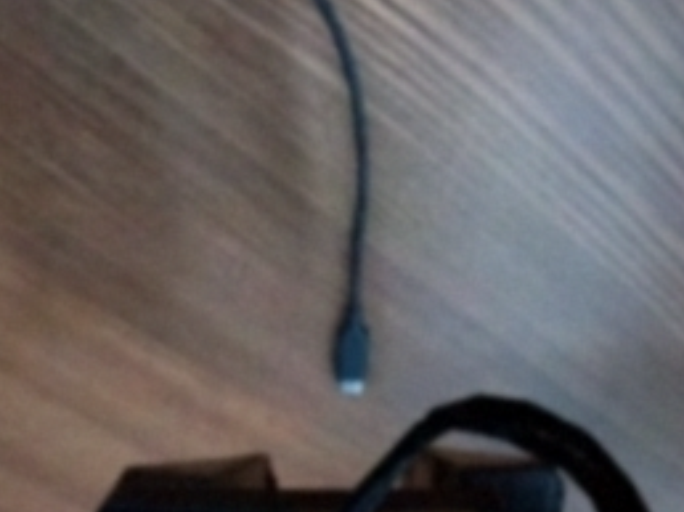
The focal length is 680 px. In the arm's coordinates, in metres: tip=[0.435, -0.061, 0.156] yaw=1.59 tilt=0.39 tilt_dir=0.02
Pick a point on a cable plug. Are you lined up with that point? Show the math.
Cable plug: pixel (353, 367)
Going straight down, the gripper lands at: (338, 340)
Offset right in the image ≈ 0.005 m
Offset up in the image ≈ -0.012 m
Image right, in the arm's axes = (cos(yaw), sin(yaw)) = (cos(1.59), sin(1.59)) = (-0.019, 1.000)
Image up, in the arm's axes = (-sin(yaw), cos(yaw)) = (-1.000, -0.019)
Move = offset right * image right + offset up * image up = 0.005 * (-0.019, 1.000) + (-0.012) * (-1.000, -0.019) = (0.012, 0.005) m
New position = tip + move = (0.435, -0.061) + (0.012, 0.005) = (0.447, -0.056) m
Distance to move = sqrt(0.012^2 + 0.005^2) = 0.013 m
Lined up (within 0.02 m)? 0.013 < 0.02, so yes
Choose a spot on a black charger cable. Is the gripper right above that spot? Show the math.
Black charger cable: pixel (340, 38)
Going straight down, the gripper lands at: (338, 340)
Offset right in the image ≈ 0.000 m
Offset up in the image ≈ 0.107 m
Image right, in the arm's axes = (cos(yaw), sin(yaw)) = (cos(1.59), sin(1.59)) = (-0.019, 1.000)
Image up, in the arm's axes = (-sin(yaw), cos(yaw)) = (-1.000, -0.019)
Move = offset right * image right + offset up * image up = 0.000 * (-0.019, 1.000) + 0.107 * (-1.000, -0.019) = (-0.107, -0.002) m
New position = tip + move = (0.435, -0.061) + (-0.107, -0.002) = (0.328, -0.063) m
Distance to move = sqrt((-0.107)^2 + (-0.002)^2) = 0.107 m
Lined up (within 0.02 m)? 0.107 >= 0.02, so no
